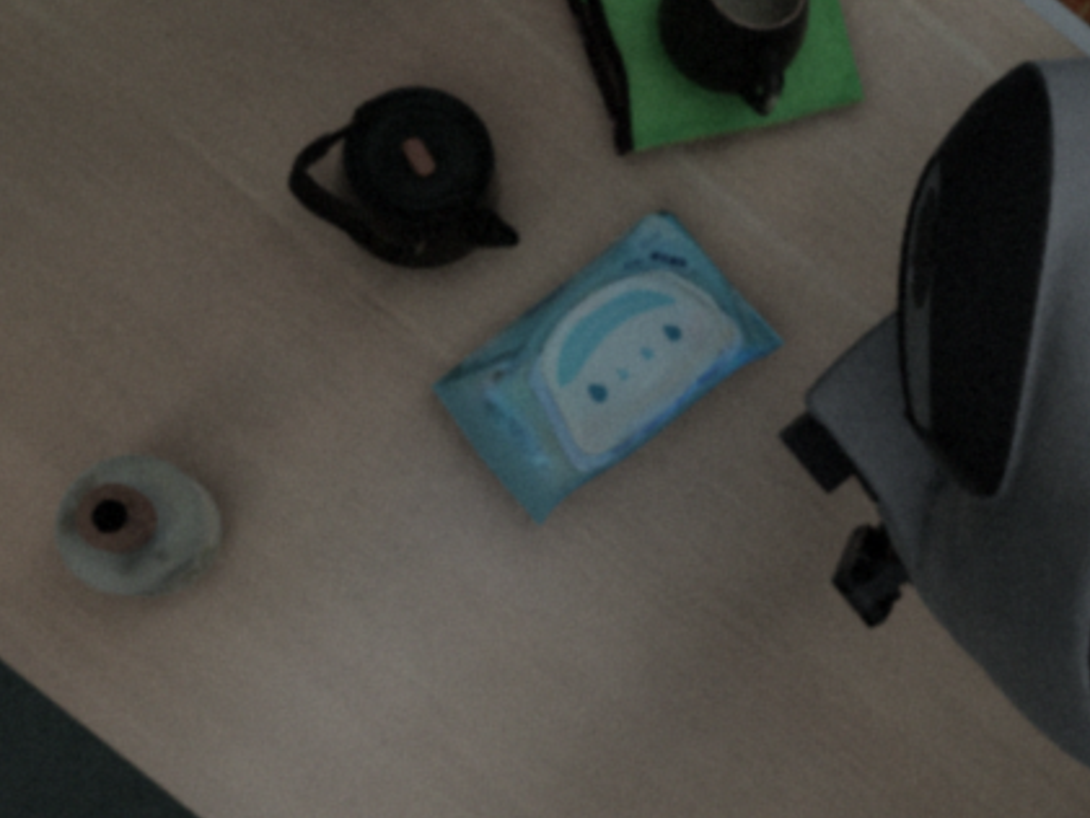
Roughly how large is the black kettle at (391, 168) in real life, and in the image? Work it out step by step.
True size ~ 9.4 cm
Edge pixels: (372, 101), (420, 269)
Size in pixels = sqrt((420 - 372)**2 + (269 - 101)**2) = 175 px
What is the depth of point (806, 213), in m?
0.74
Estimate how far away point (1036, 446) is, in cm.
27.2
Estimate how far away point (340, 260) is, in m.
0.68
